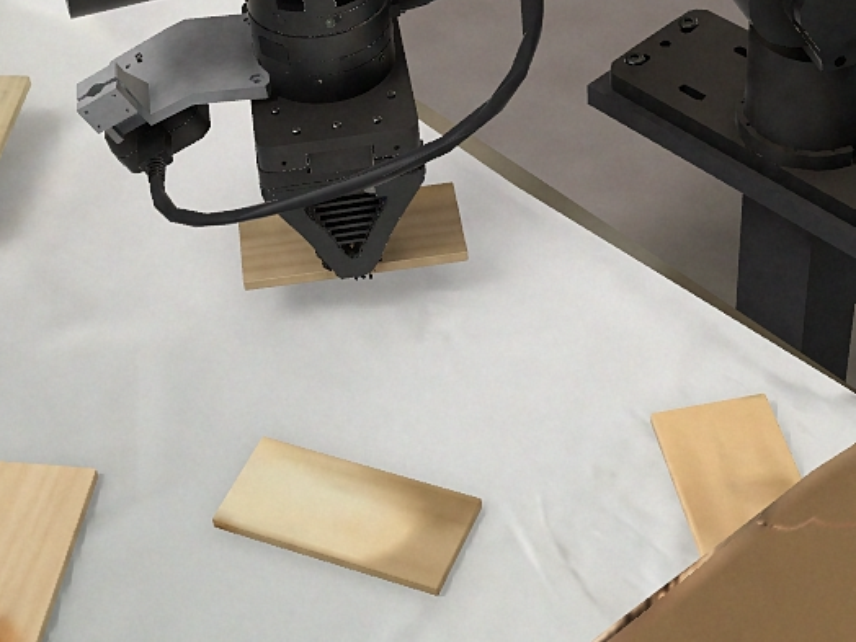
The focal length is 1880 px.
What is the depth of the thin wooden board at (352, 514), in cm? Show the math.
Physical size ~ 9.9 cm
Opposite edges: (236, 479), (462, 548)
Size in pixels = sqrt((462 - 236)**2 + (548 - 479)**2) = 236 px
Distance = focal length * physical size / size in pixels = 1880 * 9.9 / 236 = 78.9 cm
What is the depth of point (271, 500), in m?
0.760
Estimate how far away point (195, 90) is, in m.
0.751
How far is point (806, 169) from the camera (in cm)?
84.8
